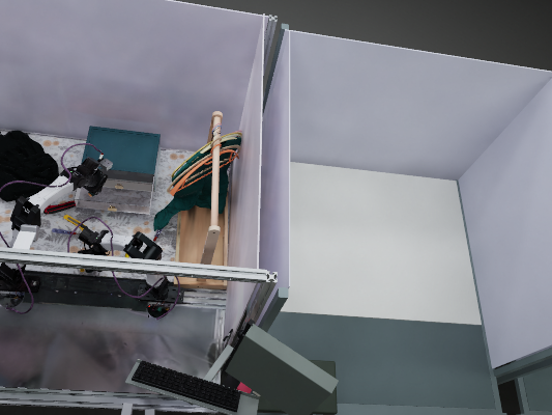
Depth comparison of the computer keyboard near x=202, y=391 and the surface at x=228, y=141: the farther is the surface at x=228, y=141.
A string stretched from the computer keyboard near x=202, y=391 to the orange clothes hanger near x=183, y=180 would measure 0.81 m.
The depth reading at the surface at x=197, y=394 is 1.80 m.
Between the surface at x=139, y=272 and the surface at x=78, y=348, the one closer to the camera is the surface at x=139, y=272.
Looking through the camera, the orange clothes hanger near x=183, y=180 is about 2.13 m away.
